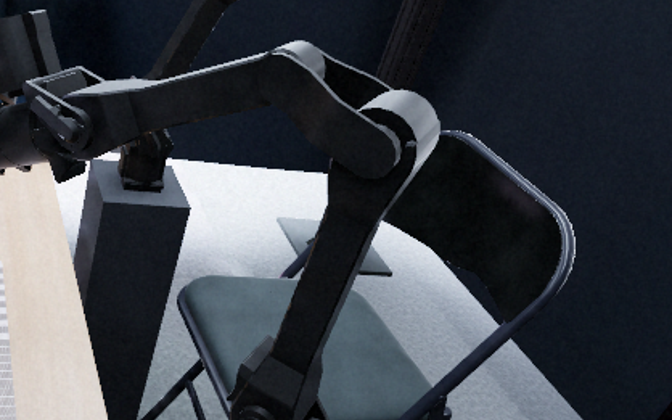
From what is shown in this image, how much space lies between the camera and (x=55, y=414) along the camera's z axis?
27.65 inches

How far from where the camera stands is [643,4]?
1.74 metres

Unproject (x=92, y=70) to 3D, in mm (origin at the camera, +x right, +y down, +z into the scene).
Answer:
(-686, -394, 2059)

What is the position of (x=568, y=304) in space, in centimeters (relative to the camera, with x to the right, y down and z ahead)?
(50.4, 22.0, 183.2)

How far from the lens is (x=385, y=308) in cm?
229.4

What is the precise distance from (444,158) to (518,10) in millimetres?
910

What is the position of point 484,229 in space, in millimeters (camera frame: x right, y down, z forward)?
(217, 33, 1234)

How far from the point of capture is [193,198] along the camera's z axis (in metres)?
2.51

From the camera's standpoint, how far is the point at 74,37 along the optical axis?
2006 mm

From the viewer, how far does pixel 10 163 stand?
0.66 meters

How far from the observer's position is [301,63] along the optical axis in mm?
535

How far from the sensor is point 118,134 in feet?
1.96

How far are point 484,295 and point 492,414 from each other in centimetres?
30.5

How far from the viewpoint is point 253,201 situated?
2.63 metres
